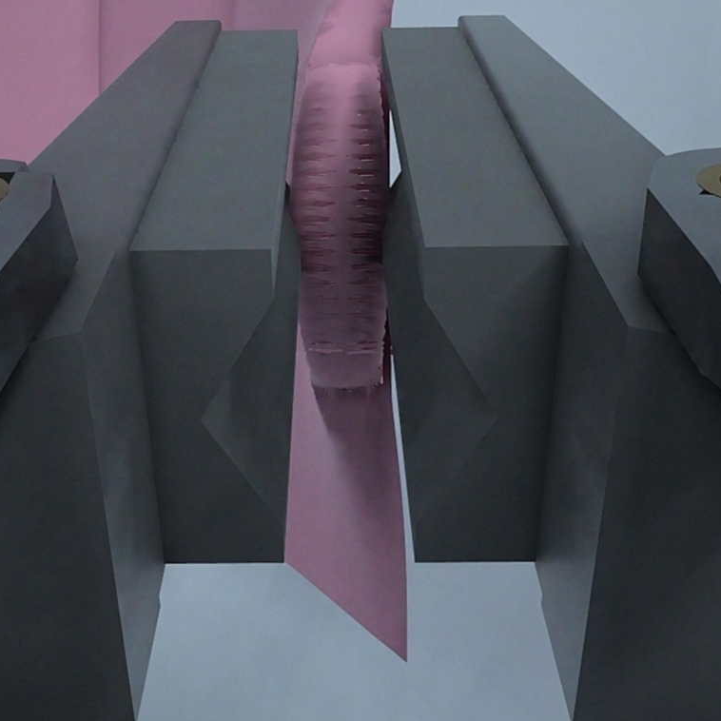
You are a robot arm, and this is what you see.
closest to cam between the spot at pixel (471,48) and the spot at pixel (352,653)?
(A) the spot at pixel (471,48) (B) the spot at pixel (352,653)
(A) the spot at pixel (471,48)
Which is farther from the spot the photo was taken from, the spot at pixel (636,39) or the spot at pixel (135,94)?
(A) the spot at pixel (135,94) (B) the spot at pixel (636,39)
(B) the spot at pixel (636,39)
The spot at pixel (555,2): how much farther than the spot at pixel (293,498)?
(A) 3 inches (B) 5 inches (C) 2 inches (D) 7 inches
(B) 5 inches
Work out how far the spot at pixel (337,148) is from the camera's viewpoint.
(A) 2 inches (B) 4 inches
(B) 4 inches
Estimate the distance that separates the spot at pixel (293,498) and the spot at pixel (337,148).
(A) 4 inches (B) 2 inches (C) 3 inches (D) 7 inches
(C) 3 inches
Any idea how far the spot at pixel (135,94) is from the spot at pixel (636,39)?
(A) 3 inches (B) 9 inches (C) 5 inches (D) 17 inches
(B) 9 inches
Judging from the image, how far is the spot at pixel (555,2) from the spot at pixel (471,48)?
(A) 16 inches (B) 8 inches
(B) 8 inches
